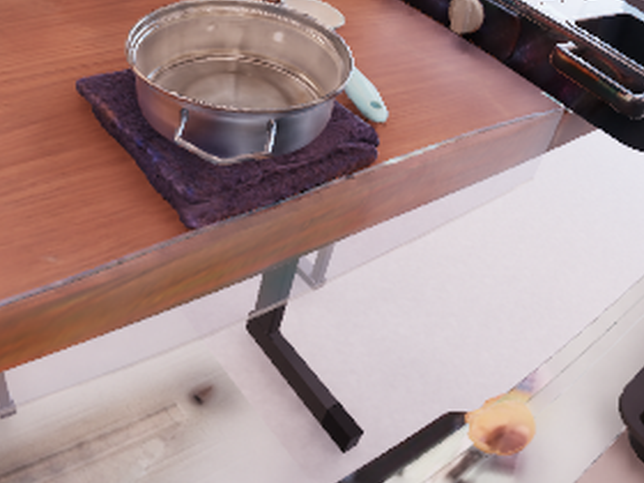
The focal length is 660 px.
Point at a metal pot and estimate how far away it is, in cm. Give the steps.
Position in the image: (185, 54)
Opposite edges: (138, 95), (351, 55)
Span in pixels = sqrt((351 - 138)**2 + (95 - 55)**2) = 217 px
Actual span ~ 9.6 cm
Depth = focal length * actual span / span in pixels = 660 * 9.6 / 217 = 29.2 cm
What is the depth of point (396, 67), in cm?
38.8
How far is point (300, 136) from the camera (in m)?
0.268
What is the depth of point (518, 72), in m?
0.408
